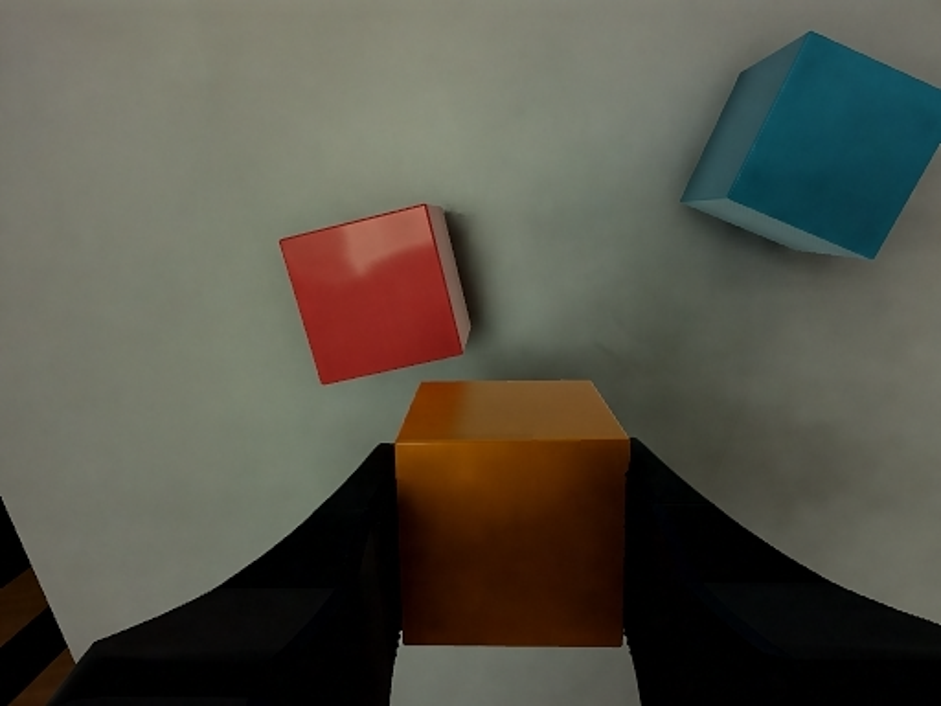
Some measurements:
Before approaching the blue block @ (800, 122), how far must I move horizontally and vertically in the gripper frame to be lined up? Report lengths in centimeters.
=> 6.8 centimeters right; 6.6 centimeters up
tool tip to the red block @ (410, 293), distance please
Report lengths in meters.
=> 0.055 meters
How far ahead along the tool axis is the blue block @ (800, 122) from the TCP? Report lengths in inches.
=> 1.8 inches
